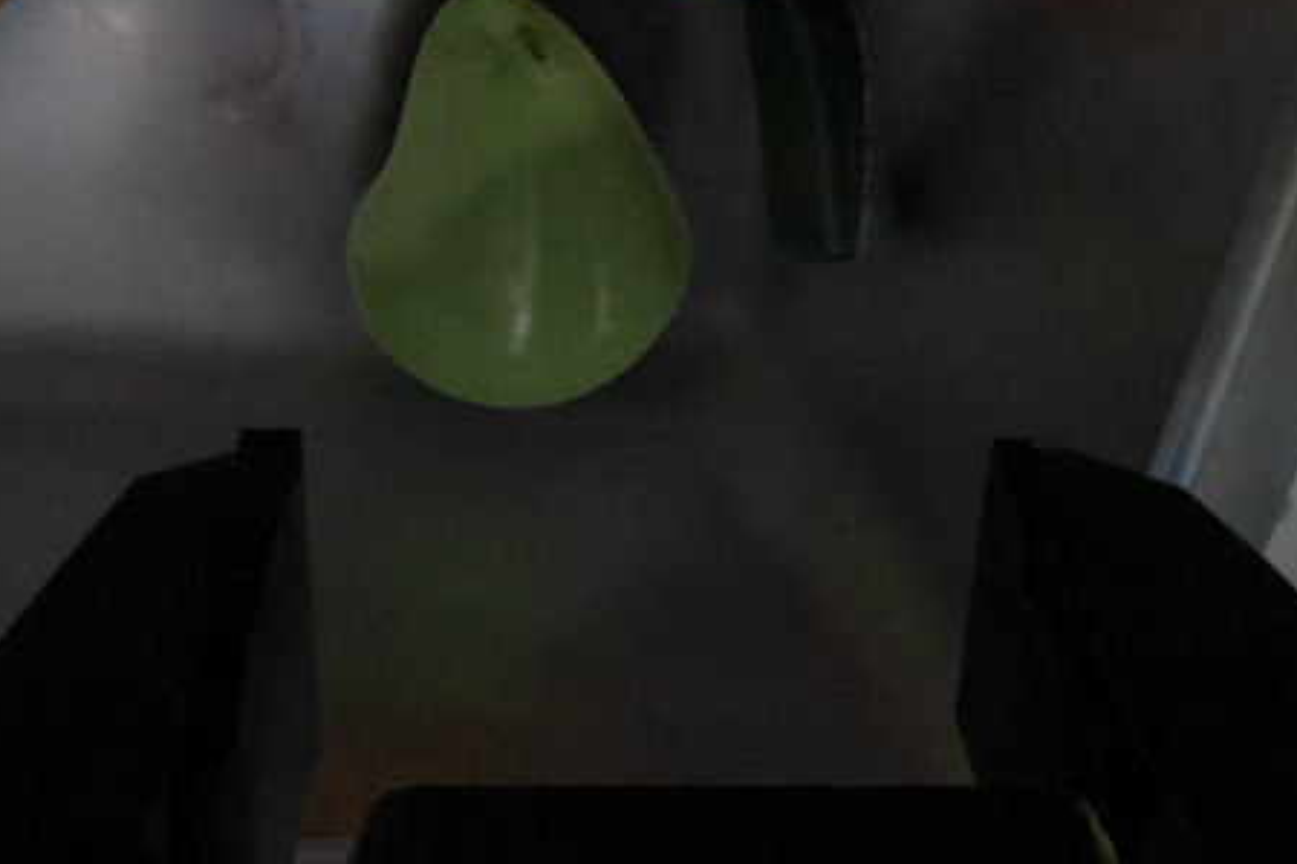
### The green toy at x=460, y=232 — how wide is it in reality (centimetres)? Just the number.
3

